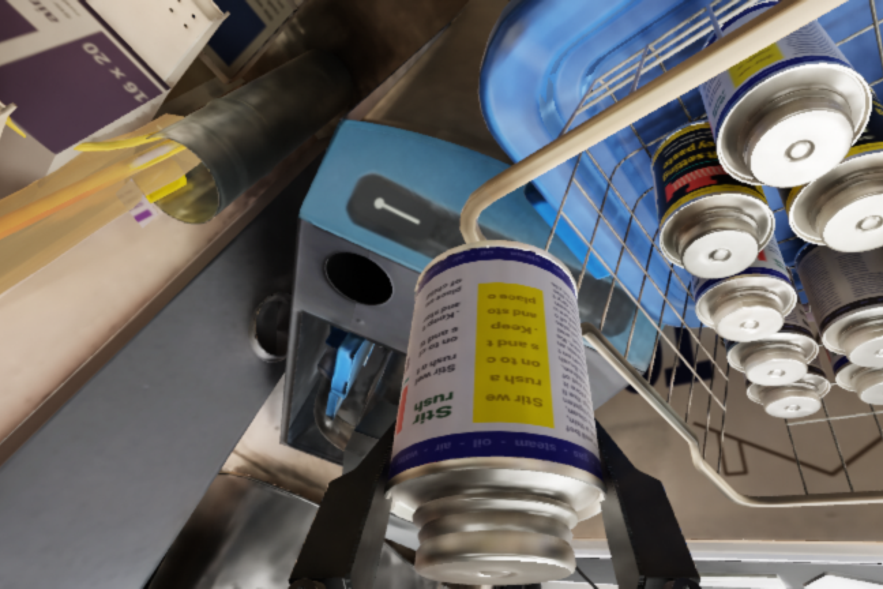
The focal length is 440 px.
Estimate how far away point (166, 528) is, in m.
0.739
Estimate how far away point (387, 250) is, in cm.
50.8
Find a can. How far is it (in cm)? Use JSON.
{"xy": [474, 435], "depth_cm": 11.3}
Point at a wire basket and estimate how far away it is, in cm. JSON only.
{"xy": [602, 126], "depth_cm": 16.5}
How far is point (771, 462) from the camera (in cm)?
81.1
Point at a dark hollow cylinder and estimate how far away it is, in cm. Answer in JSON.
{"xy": [315, 96], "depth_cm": 104.2}
